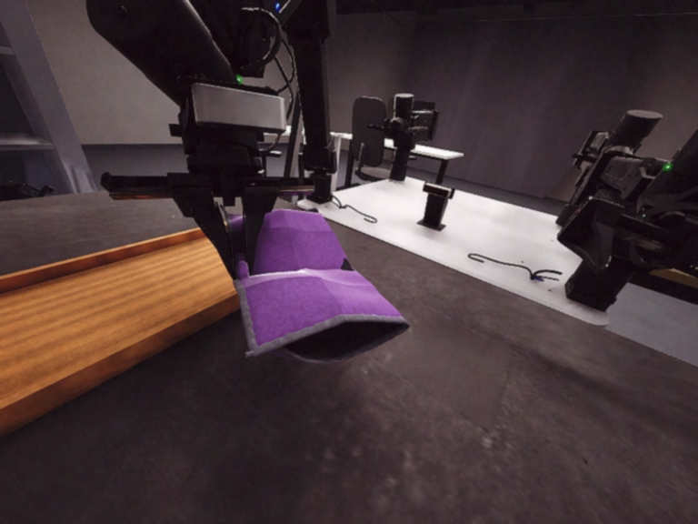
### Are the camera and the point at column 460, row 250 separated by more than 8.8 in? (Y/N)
Y

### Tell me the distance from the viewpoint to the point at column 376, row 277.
about 16.6 in

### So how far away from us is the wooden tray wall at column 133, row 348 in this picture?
about 9.1 in

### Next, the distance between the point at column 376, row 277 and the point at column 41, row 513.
about 14.9 in

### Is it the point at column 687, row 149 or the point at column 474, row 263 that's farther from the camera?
the point at column 474, row 263

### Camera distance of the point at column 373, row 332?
about 7.9 in

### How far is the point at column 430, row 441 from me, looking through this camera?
about 8.4 in

